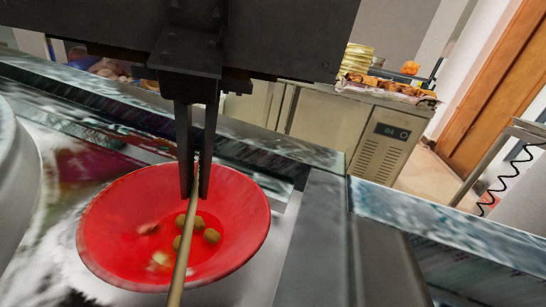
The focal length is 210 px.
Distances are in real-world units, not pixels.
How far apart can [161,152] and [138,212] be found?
106mm

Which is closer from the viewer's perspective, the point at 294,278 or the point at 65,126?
the point at 294,278

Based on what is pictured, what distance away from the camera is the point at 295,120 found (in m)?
1.491

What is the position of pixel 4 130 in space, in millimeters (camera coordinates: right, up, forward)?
(-251, 22, 196)

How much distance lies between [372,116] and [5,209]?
146.7cm

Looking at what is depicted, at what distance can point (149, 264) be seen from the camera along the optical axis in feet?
0.550

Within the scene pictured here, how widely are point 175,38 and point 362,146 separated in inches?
58.30

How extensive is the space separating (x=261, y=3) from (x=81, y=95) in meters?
0.411

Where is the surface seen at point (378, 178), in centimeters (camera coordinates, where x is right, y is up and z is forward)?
(74.4, -17.3, 147.3)

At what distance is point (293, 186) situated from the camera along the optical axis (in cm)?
27.8

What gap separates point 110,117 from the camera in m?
0.342

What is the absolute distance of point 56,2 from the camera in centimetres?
8.9

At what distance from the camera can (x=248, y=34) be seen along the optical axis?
0.108 meters

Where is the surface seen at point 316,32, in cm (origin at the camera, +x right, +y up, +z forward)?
(2.4, 6.6, 11.4)

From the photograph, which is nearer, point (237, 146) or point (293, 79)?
point (293, 79)

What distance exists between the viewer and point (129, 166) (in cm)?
27.6

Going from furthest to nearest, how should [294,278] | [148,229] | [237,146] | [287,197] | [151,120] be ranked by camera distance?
[151,120], [237,146], [287,197], [148,229], [294,278]

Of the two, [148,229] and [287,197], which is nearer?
[148,229]

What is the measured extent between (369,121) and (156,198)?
54.16 inches

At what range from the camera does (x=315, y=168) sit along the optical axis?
0.277 m

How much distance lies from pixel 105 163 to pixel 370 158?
1464 millimetres

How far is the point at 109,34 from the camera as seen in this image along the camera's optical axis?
3.83 inches

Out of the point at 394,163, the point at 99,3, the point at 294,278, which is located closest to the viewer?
the point at 99,3
